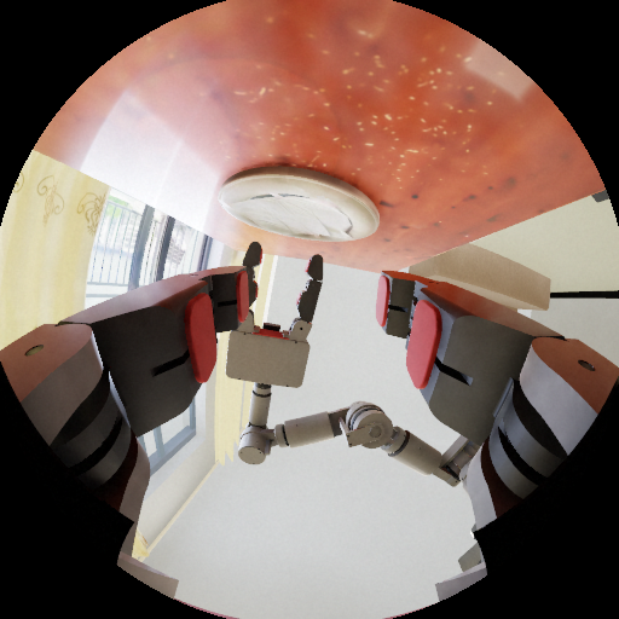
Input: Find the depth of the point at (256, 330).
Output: About 44.9 centimeters
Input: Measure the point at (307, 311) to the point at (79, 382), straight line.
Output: About 43.9 centimeters
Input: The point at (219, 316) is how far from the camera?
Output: About 13.2 centimeters
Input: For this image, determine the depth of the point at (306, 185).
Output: About 20.0 centimeters
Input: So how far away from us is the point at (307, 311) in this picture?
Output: About 46.1 centimeters
